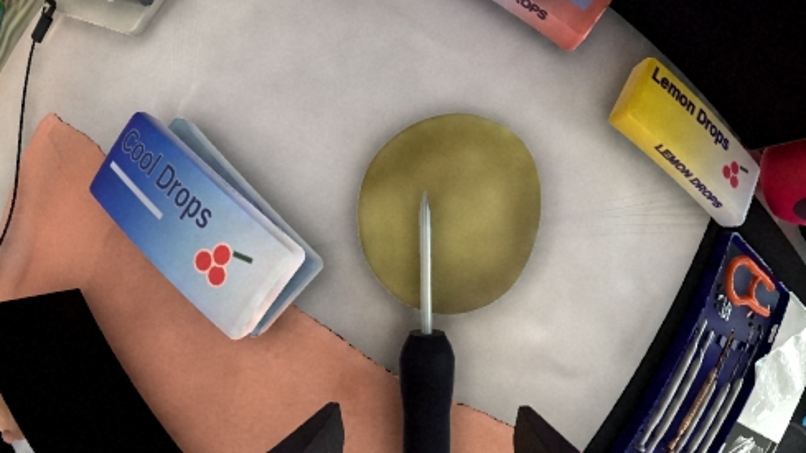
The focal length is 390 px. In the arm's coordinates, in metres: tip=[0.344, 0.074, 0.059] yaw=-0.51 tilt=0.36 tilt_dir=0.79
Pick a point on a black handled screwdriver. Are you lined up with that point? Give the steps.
Black handled screwdriver: at (429, 429)
Where the gripper would land: (422, 390)
Gap right in the picture: about 0.002 m
Gap up in the picture: about -0.016 m
Picture right, in the arm's axes = (cos(yaw), sin(yaw)) = (cos(-0.51), sin(-0.51)) = (0.873, -0.488)
Picture up, in the arm's axes = (-sin(yaw), cos(yaw)) = (0.488, 0.873)
Move = gap right * picture right + gap up * picture up = 0.002 * (0.873, -0.488) + (-0.016) * (0.488, 0.873) = (-0.006, -0.015) m
New position = tip + move = (0.344, 0.074) + (-0.006, -0.015) = (0.338, 0.059) m
Length of the move = sqrt((-0.006)^2 + (-0.015)^2) = 0.016 m
Lined up (within 0.02 m)? 0.016 < 0.02, so yes
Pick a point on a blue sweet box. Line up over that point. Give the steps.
Blue sweet box: at (150, 172)
Where the gripper would land: (422, 390)
Gap right in the picture: about -0.096 m
Gap up in the picture: about 0.076 m
Picture right, in the arm's axes = (cos(yaw), sin(yaw)) = (cos(-0.51), sin(-0.51)) = (0.873, -0.488)
Picture up, in the arm's axes = (-sin(yaw), cos(yaw)) = (0.488, 0.873)
Move = gap right * picture right + gap up * picture up = -0.096 * (0.873, -0.488) + 0.076 * (0.488, 0.873) = (-0.047, 0.113) m
New position = tip + move = (0.344, 0.074) + (-0.047, 0.113) = (0.297, 0.187) m
Length of the move = sqrt((-0.047)^2 + 0.113^2) = 0.122 m
Lined up before moving (within 0.02 m)? 0.122 >= 0.02, so no
